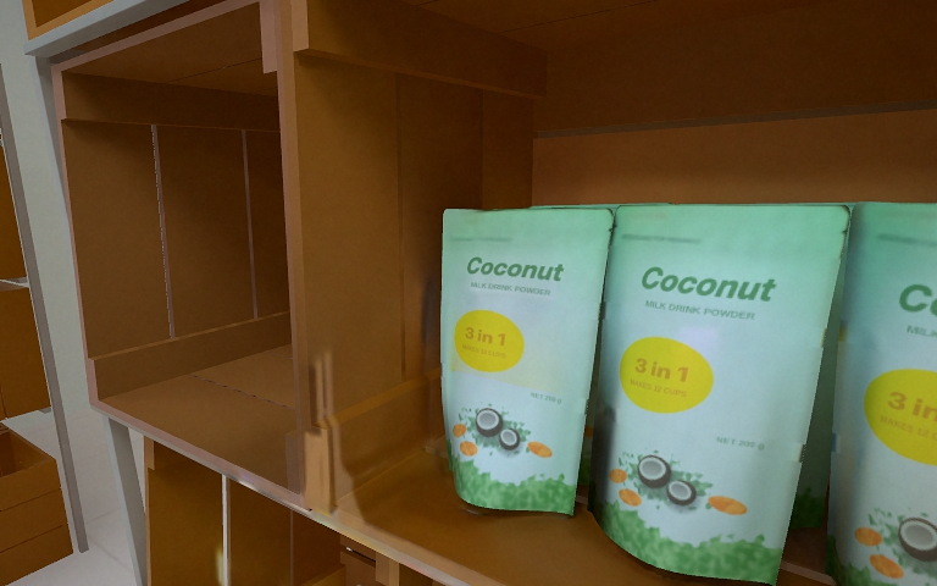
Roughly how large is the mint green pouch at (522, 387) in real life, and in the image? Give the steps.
Physical span ≈ 22.8 cm
Edge pixels: (519, 510), (528, 210)
Span in pixels = √((528 − 519)² + (510 − 210)²) = 300 px
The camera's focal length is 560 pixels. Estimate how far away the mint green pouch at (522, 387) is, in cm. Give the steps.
Depth = focal length × physical span / span in pixels = 560 × 22.8 / 300 = 42.6 cm
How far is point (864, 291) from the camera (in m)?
0.338
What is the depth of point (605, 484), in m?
0.401
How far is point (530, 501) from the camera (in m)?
0.418
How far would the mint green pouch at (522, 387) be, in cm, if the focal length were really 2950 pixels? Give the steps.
Depth = focal length × physical span / span in pixels = 2950 × 22.8 / 300 = 224.2 cm
